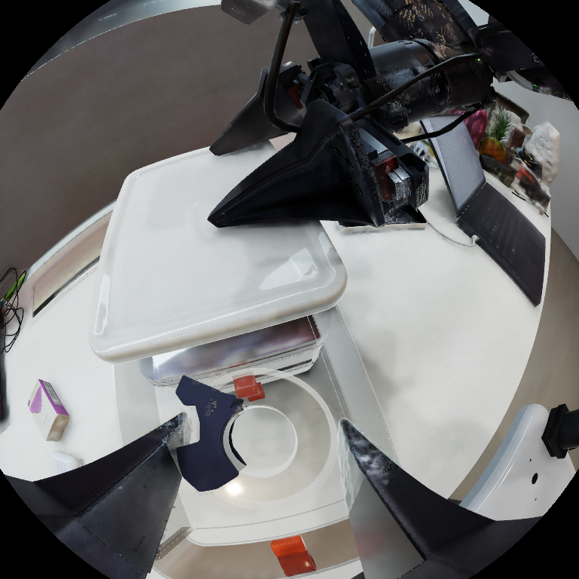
Going straight from the laptop at 511,228 to the pouch at 522,184 covers 13.6 inches.
Going straight from the pineapple at 497,148 to the small dark bag at 496,169 covers 3.4 inches.
Going straight from pixel 124,255 to pixel 392,369 covers 10.5 inches.
Going straight from pixel 82,273 to pixel 89,141 covers 9.3 inches.
Going straight from pixel 261,101 to pixel 414,405 covers 12.6 inches.
The photo places the small dark bag at 496,169 at a depth of 18.9 inches.
